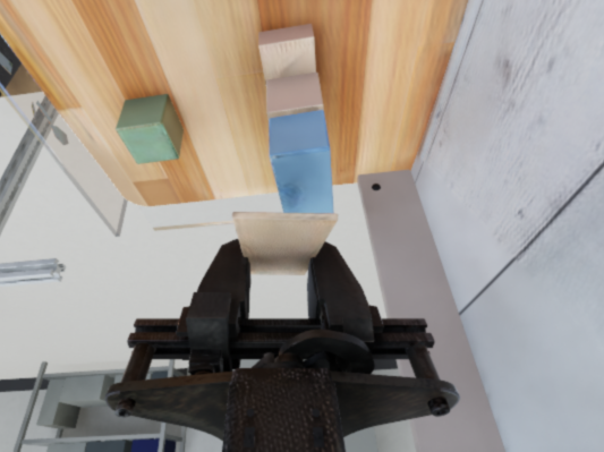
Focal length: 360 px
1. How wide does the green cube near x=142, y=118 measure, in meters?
About 0.043 meters
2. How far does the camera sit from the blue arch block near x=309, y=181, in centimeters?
About 18.6 centimeters
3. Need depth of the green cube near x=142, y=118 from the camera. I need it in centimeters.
About 21.3 centimeters
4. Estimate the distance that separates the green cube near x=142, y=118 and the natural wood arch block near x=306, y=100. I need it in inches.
About 3.9 inches
